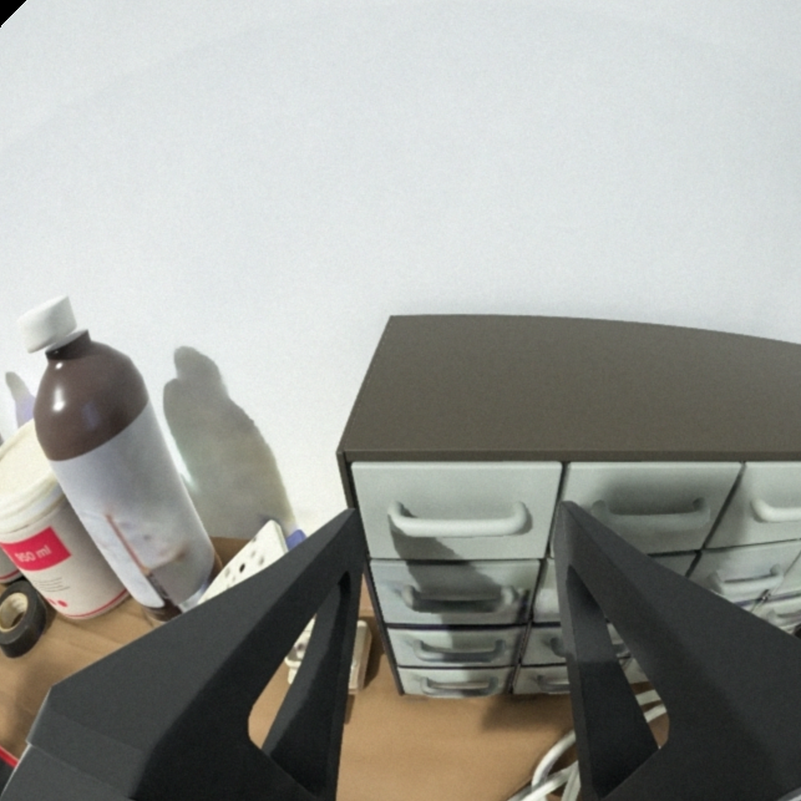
the bottle at pixel (127,522) or the black tape roll at pixel (14,603) closer to end-of-arm tool ... bottle
fingertip-to-point (513,654) lateral offset (cm) ... right by 2.2
point (540,546) left or right of hand ... right
axial distance tip to point (513,654) (cm) ... 2.2
